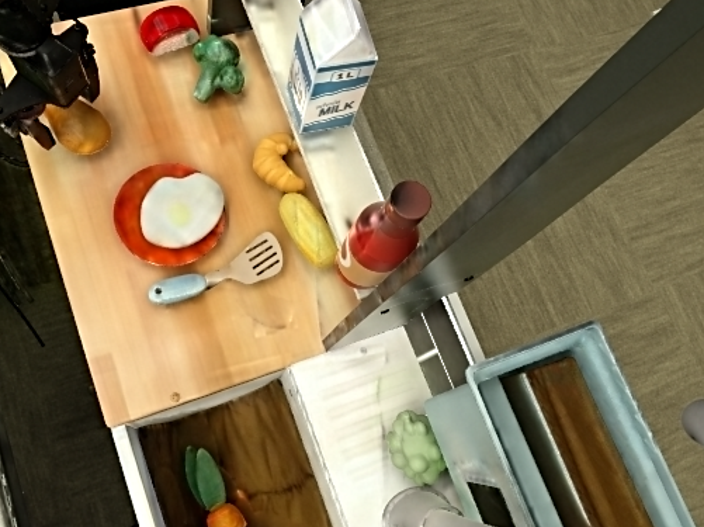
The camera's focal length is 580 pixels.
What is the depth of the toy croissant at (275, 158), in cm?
53.0
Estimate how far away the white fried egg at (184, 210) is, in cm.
49.7
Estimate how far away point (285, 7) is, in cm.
43.1
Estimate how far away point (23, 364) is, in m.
1.008
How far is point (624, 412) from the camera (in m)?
0.368
